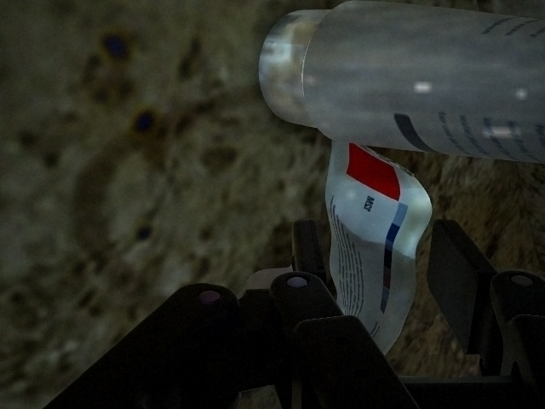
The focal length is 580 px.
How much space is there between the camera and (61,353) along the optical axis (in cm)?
15.5

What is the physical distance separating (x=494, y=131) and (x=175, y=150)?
0.085m

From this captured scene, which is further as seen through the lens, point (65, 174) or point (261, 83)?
point (261, 83)

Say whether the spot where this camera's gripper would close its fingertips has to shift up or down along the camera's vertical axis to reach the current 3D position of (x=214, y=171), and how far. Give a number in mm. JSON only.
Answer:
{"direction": "up", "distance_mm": 23}

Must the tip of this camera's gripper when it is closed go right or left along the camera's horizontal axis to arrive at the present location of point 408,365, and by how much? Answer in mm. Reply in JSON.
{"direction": "right", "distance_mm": 34}

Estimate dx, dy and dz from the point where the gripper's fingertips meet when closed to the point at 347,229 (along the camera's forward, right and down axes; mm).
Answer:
(5, -6, -6)

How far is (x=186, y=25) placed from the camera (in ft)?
0.507

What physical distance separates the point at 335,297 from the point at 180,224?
8.0 cm

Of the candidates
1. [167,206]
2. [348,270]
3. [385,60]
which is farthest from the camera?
[348,270]

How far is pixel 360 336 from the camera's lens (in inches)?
3.79

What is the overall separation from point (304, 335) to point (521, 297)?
0.162 feet

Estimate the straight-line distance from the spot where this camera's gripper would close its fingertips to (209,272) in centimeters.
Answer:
5.0

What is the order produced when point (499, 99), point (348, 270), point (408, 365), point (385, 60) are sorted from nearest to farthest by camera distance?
point (499, 99) → point (385, 60) → point (348, 270) → point (408, 365)

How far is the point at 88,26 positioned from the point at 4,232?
0.053 m

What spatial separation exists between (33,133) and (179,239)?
2.04 inches

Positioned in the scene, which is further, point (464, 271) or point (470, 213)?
point (470, 213)

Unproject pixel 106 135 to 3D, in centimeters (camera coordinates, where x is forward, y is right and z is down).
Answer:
(14.8, -4.2, -1.8)

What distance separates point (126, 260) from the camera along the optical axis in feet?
0.526

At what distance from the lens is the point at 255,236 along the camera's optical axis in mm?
188

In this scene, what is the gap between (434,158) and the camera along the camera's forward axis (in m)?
0.241

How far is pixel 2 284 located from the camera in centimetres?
14.0

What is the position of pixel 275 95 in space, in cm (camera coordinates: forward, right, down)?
(17.0, 0.1, -3.2)

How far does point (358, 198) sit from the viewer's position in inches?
6.68

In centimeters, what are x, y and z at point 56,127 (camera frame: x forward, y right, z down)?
(13.9, -5.2, -1.9)

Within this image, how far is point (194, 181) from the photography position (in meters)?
0.168

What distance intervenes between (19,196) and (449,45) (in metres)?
0.103

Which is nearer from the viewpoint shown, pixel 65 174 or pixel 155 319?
pixel 155 319
